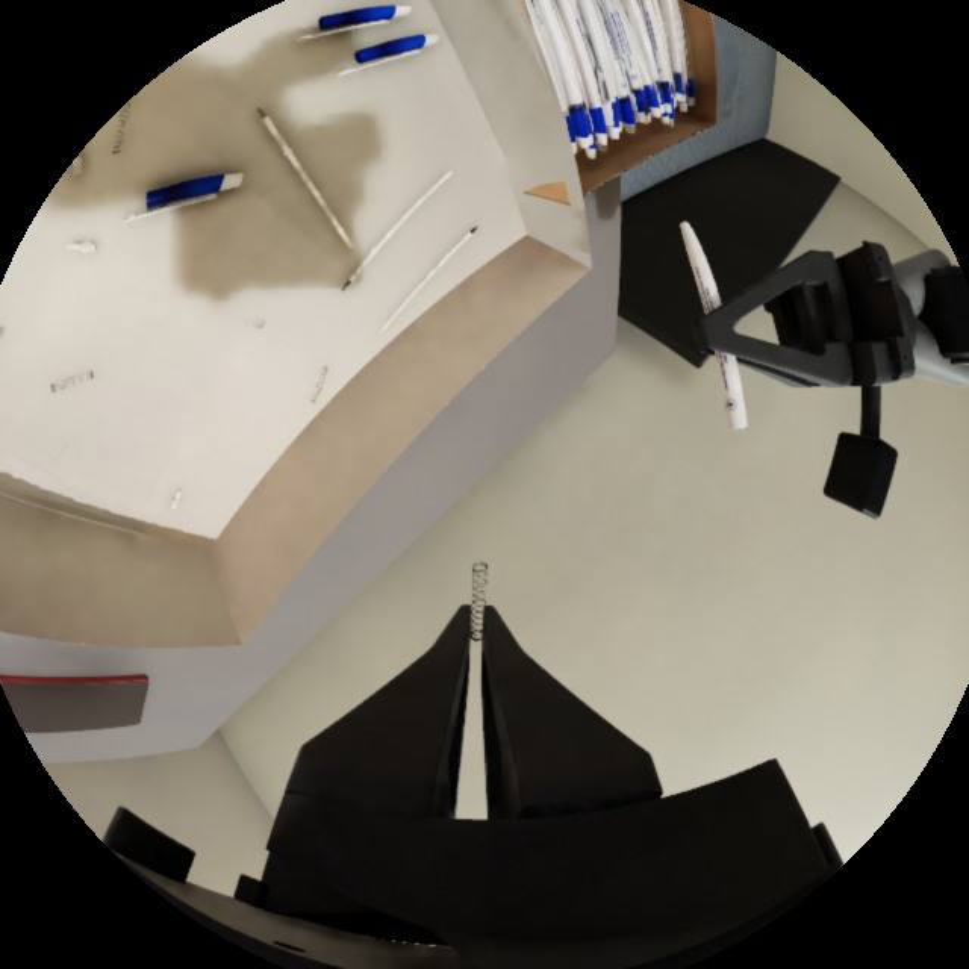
Input: What's the sideways correction so the jaws line up with the white pen barrel located at (725,364)?
A) 115 mm left
B) 115 mm right
Output: B)
Input: What's the sideways correction so the jaws line up with the finished pen located at (586,90)?
A) 68 mm left
B) 68 mm right
Output: B)
Input: How much more forward travel do the fingers need to be level with the white pen barrel located at (725,364)?
A) 58 mm
B) 103 mm
Output: A)
